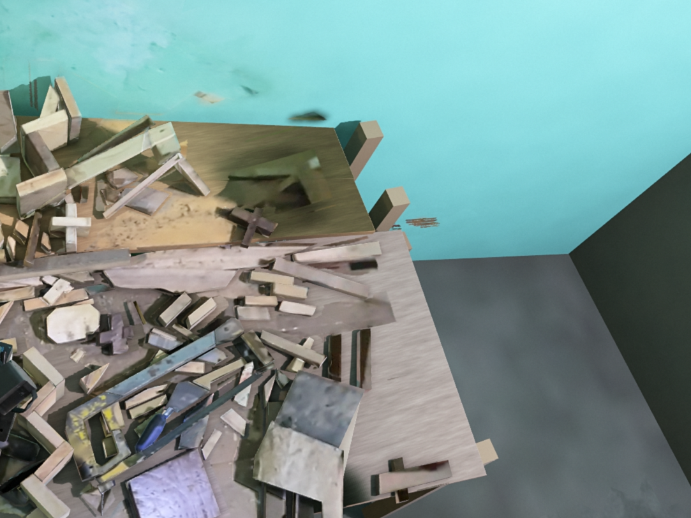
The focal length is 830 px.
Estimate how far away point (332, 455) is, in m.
1.530
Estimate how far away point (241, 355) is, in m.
1.634
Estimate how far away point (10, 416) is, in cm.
128.7
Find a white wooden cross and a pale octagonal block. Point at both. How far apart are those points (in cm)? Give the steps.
White wooden cross: at (69, 231), depth ≈ 151.6 cm
Pale octagonal block: at (71, 319), depth ≈ 153.0 cm
Difference in the image plane ≈ 16.0 cm
Depth difference = 153.0 - 151.6 = 1.4 cm
Distance = sqrt(difference in the image plane^2 + depth difference^2) = sqrt(16.0^2 + 1.4^2) = 16.1 cm
